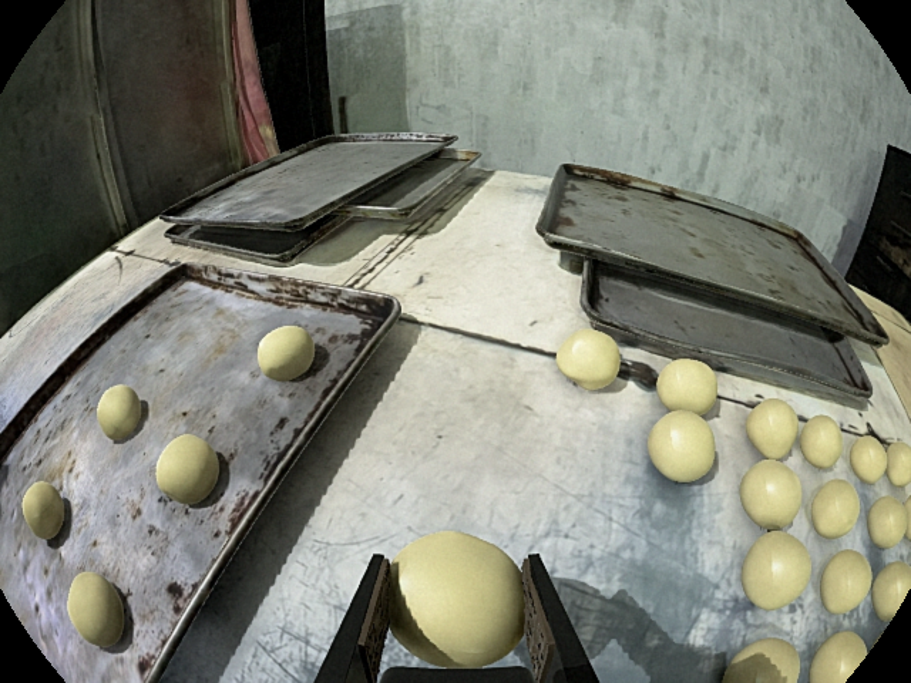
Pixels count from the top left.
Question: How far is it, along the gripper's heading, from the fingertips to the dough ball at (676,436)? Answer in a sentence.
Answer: Along the tool axis, the dough ball at (676,436) sits beyond the tool tip by 11.0 cm.

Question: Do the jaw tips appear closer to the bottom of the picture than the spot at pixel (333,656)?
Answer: No.

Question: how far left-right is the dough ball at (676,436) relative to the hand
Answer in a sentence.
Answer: The left/right displacement of the dough ball at (676,436) relative to the tool tip is 16.5 cm right.

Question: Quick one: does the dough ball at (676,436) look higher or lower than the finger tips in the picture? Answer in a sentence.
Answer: In the picture, the dough ball at (676,436) appears higher than the finger tips.

